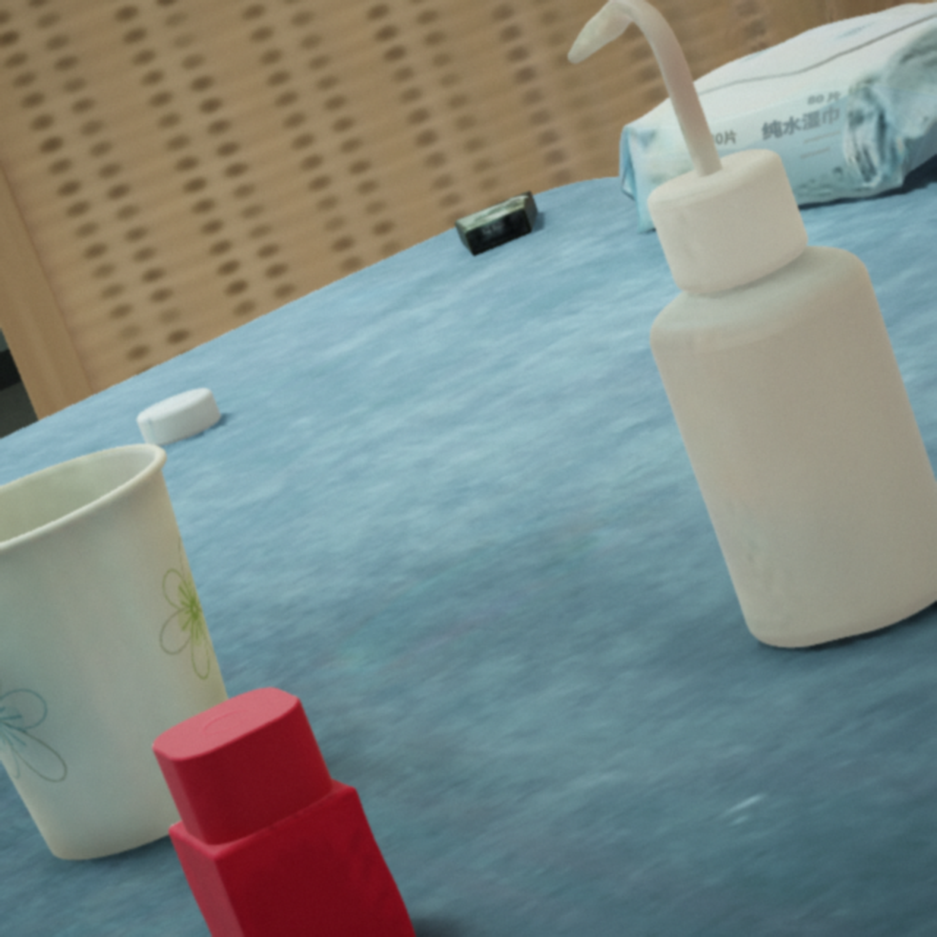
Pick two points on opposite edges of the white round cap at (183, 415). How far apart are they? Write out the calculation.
True size ≈ 3.2 cm
Endpoints: (141, 431), (216, 403)
Size in pixels = √((216 − 141)² + (431 − 403)²) = 80 px
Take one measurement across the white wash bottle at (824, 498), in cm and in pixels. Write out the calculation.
True size ≈ 8.4 cm
Endpoints: (749, 282), (870, 630)
Size in pixels = √((870 − 749)² + (630 − 282)²) = 368 px
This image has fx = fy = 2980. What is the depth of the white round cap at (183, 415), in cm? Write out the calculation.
Distance from the camera = focal length × true size ÷ size in pixels = 2980 × 3.2 ÷ 80 = 119.2 cm
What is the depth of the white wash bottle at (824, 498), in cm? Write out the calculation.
Distance from the camera = focal length × true size ÷ size in pixels = 2980 × 8.4 ÷ 368 = 68.0 cm
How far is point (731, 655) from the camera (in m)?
0.701
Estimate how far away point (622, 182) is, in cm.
129.4
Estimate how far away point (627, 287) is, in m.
1.168
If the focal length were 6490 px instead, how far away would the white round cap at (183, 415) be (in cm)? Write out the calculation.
Distance from the camera = focal length × true size ÷ size in pixels = 6490 × 3.2 ÷ 80 = 259.6 cm
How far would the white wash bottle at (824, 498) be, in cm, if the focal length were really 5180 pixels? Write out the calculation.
Distance from the camera = focal length × true size ÷ size in pixels = 5180 × 8.4 ÷ 368 = 118.2 cm
